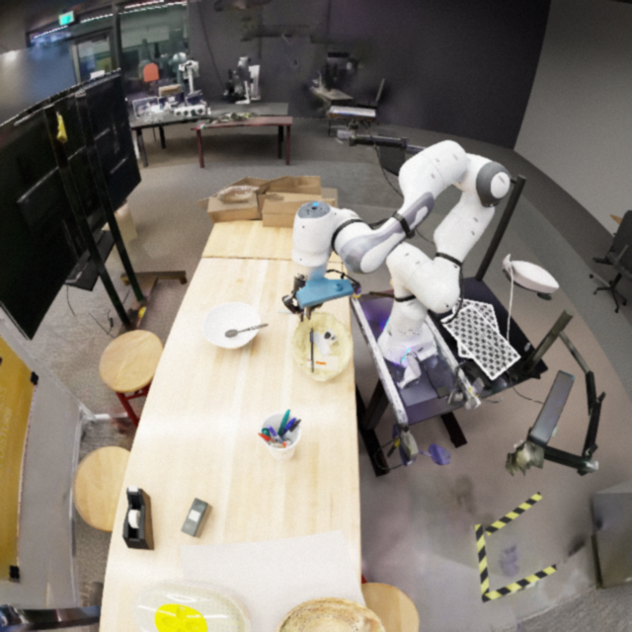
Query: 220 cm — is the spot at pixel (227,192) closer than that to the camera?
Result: Yes.
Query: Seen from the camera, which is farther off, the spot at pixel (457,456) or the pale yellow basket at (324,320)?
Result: The spot at pixel (457,456).
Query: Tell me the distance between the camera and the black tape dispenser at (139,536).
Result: 52.3 cm.
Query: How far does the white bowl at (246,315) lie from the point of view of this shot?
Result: 99.6 cm.
